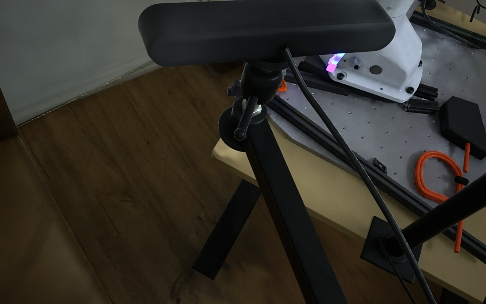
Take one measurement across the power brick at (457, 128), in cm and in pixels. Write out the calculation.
True span ≈ 8.4 cm
Edges: (440, 130), (484, 126)
Span in the image = √((484 - 440)² + (130 - 126)²) = 44 px
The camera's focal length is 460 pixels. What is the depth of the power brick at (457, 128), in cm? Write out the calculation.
Depth = focal length · true span / span in the image = 460 · 8.4 / 44 = 87.8 cm
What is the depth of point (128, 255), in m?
1.454
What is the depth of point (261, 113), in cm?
39.0
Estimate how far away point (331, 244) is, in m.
1.608
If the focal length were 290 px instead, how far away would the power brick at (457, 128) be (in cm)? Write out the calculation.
Depth = focal length · true span / span in the image = 290 · 8.4 / 44 = 55.4 cm
